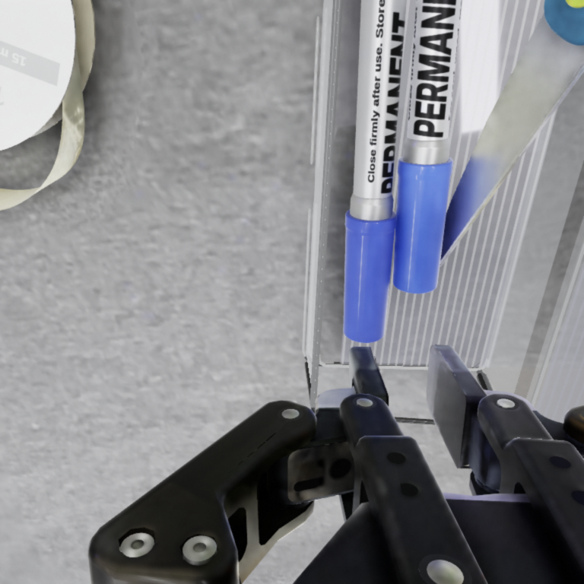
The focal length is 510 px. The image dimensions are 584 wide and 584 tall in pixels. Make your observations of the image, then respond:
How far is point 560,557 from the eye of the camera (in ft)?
0.25

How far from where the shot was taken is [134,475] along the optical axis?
0.25m

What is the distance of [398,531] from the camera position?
76 millimetres

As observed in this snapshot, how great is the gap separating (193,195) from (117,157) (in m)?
0.03

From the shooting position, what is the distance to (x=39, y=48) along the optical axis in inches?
5.71

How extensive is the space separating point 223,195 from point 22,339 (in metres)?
0.11

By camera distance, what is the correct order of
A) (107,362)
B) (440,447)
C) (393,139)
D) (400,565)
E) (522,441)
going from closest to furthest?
(400,565) → (522,441) → (393,139) → (107,362) → (440,447)

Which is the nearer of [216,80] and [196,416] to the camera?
[216,80]

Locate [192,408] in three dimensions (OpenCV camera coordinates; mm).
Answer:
(-46, 54, 233)

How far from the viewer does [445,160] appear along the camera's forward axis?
0.516ft

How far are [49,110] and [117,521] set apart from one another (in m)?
0.12

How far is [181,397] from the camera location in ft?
0.76

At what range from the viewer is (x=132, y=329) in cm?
21.3

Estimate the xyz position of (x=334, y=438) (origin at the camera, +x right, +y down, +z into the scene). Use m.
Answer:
(0.010, 0.034, 0.118)

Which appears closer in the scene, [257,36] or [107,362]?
[257,36]

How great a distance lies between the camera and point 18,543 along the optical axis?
27.8 centimetres

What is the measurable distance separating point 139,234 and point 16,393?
0.10m
